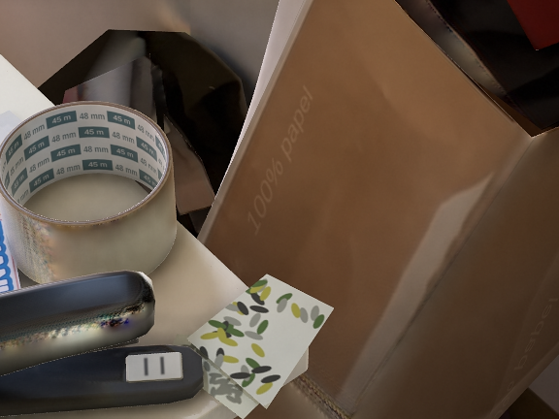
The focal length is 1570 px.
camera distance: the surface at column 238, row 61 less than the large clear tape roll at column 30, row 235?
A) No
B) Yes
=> A)
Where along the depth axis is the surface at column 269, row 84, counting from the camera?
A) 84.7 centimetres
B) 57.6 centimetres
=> A)
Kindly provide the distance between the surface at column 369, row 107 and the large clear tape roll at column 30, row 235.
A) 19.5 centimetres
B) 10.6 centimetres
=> A)
